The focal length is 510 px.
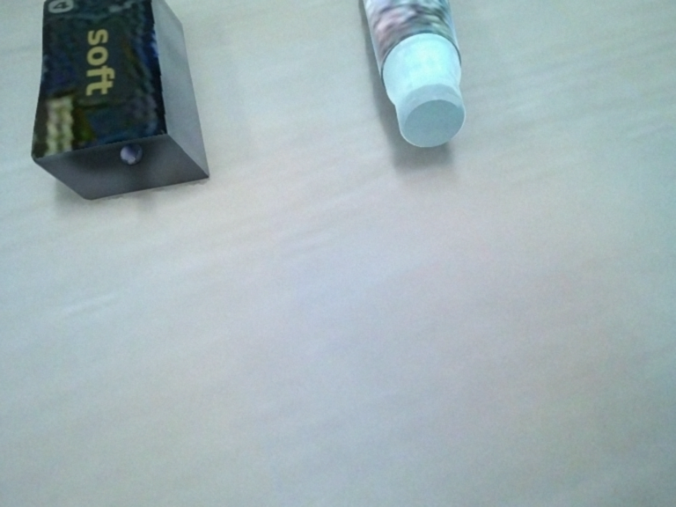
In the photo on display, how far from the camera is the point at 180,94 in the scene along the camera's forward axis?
0.213m

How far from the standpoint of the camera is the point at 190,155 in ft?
0.638

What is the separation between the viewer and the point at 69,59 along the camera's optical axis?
21.1cm

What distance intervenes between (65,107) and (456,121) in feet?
0.483

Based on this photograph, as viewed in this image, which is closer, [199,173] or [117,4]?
[199,173]

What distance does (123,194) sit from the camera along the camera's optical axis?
202mm

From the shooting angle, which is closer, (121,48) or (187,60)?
(121,48)

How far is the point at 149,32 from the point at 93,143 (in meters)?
0.066

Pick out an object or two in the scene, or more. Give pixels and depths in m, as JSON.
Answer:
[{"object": "black box", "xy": [139, 111], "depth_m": 0.191}]

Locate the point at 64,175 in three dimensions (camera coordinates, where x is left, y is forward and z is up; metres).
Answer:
(0.101, 0.189, 0.029)

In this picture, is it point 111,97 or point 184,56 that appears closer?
point 111,97

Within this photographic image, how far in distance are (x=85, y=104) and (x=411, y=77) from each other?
12.4 cm

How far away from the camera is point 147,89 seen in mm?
198

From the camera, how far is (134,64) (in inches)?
8.14

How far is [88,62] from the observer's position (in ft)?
0.688

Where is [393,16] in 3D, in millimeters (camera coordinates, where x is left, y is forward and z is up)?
(-23, 210, 98)

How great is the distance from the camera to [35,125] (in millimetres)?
190
